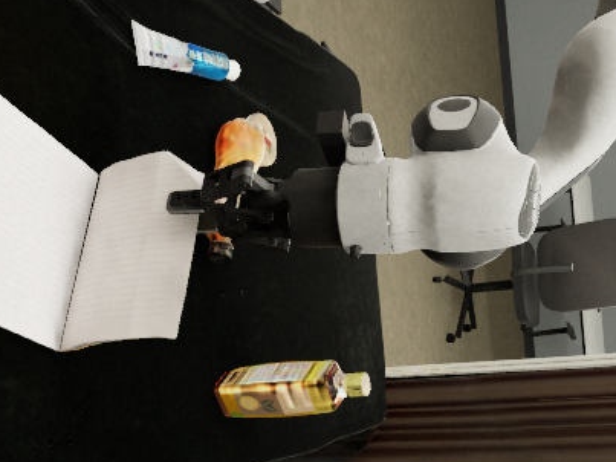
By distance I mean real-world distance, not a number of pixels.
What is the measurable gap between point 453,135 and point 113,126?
41.8cm

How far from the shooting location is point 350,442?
1.635m

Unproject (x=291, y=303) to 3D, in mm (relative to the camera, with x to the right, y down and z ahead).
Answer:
(-23, 121, 1285)

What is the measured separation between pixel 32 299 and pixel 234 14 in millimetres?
617

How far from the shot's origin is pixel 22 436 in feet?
2.500

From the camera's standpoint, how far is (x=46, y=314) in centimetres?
81.2

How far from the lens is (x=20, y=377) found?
2.540 feet

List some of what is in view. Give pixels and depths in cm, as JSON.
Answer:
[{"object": "yellow drink bottle", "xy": [260, 383], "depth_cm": 102.1}]

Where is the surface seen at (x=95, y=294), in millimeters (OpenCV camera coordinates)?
(-208, 67, 814)

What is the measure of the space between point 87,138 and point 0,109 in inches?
4.73

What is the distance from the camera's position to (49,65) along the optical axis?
0.887 metres

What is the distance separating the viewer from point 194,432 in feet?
3.291

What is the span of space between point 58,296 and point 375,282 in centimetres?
88.4

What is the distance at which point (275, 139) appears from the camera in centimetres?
128.9

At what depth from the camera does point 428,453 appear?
5.068 ft
